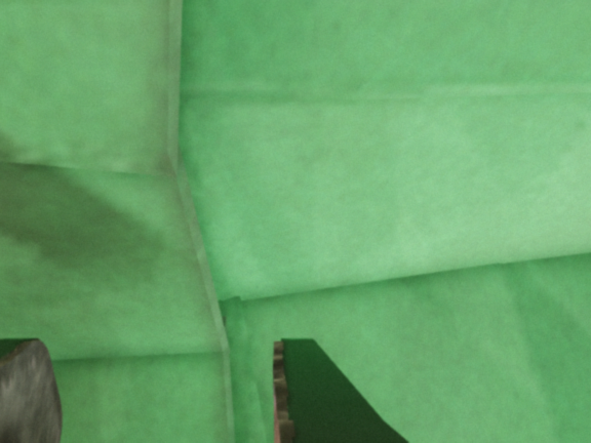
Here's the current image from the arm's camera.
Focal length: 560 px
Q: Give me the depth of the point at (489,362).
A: 14.1 centimetres
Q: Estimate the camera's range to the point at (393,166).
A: 11.0 centimetres
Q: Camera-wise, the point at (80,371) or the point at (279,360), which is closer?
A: The point at (279,360)
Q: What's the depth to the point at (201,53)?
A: 8.1 centimetres
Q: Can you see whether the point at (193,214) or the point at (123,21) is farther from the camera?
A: The point at (193,214)
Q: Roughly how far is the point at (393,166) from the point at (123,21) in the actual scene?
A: 6.4 centimetres
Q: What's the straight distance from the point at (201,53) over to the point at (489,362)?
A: 10.5 centimetres
